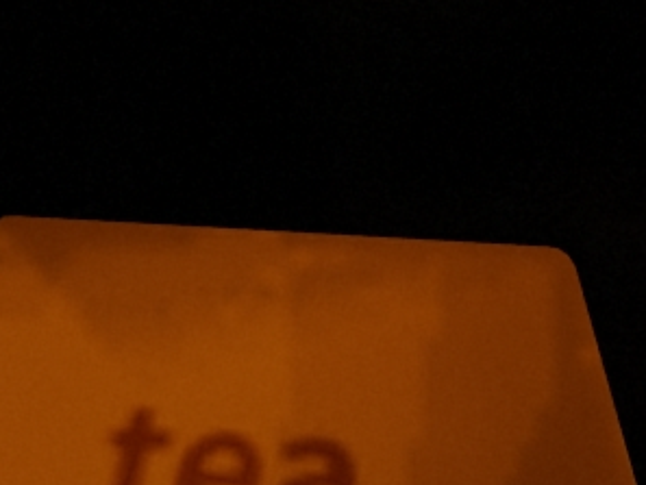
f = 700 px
Determine whether the point at (388, 114) is positioned at a distance of less than 0.13 m from the camera.
no
What's the depth to the point at (383, 120)?
The depth of the point at (383, 120) is 0.269 m.
Which is nearest the camera out of the point at (79, 268) and the point at (625, 20)?
In the depth comparison of the point at (79, 268) and the point at (625, 20), the closer one is the point at (79, 268).
Give me the depth of the point at (212, 235).
The depth of the point at (212, 235) is 0.094 m.
